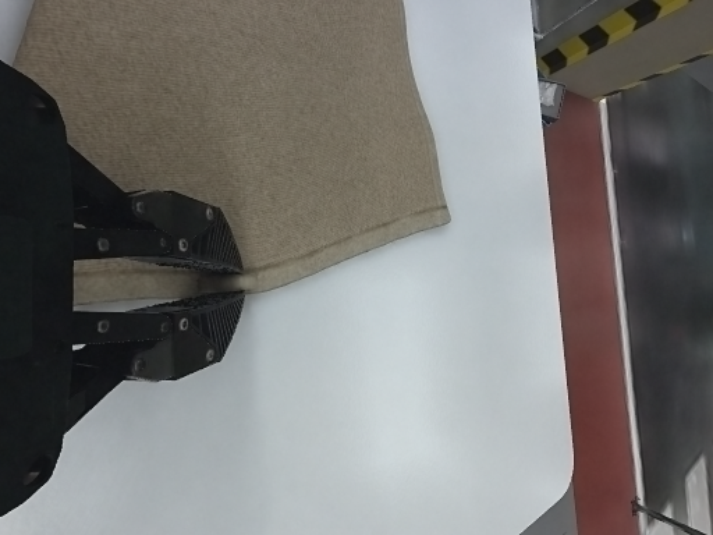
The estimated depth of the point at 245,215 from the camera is 20.9 cm.
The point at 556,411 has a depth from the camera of 38.9 cm.
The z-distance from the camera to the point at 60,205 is 6.8 cm.
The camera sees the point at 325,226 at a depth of 23.7 cm.
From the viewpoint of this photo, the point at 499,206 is 35.0 cm away.
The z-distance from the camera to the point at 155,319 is 11.4 cm.
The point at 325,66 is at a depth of 24.0 cm.
